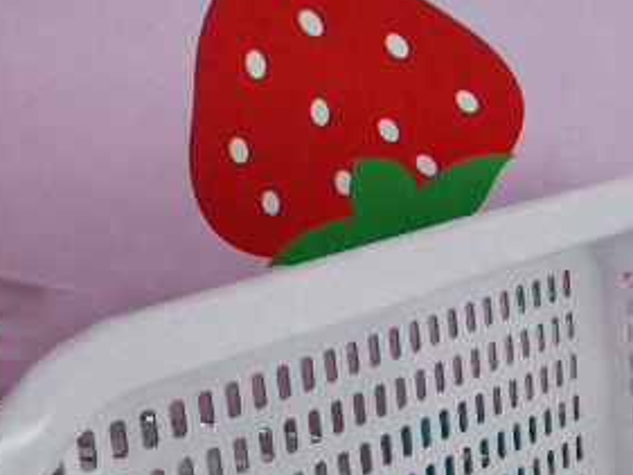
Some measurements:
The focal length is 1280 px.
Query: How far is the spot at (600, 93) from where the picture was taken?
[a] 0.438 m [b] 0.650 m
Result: [b]
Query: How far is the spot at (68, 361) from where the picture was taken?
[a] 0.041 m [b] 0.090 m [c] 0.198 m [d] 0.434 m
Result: [c]
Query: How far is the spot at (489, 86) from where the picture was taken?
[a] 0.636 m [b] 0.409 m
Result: [a]
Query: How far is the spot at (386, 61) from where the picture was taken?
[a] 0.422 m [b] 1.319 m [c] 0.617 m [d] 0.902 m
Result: [c]
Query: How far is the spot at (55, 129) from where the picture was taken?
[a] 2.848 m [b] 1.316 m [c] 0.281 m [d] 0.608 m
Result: [d]
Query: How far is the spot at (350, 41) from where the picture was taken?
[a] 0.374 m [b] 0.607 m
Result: [b]
